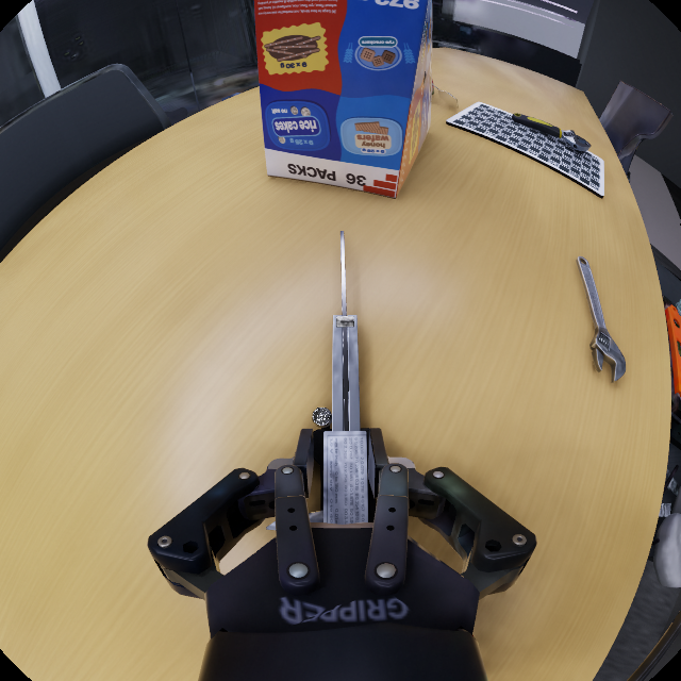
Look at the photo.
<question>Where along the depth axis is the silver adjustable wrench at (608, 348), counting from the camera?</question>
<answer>8.0 inches.</answer>
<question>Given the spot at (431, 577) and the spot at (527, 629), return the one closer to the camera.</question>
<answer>The spot at (431, 577).</answer>
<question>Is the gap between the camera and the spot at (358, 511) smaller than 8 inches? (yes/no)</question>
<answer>Yes.</answer>
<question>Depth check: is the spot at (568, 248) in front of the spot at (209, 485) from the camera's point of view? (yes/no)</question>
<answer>No.</answer>
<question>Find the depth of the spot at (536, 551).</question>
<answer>5.6 inches.</answer>
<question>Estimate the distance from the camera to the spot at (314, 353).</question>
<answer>8.6 inches.</answer>
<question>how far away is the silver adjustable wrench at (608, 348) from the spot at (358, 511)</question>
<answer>9.5 inches.</answer>
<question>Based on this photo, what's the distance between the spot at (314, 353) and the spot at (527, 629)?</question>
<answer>9.5 inches.</answer>
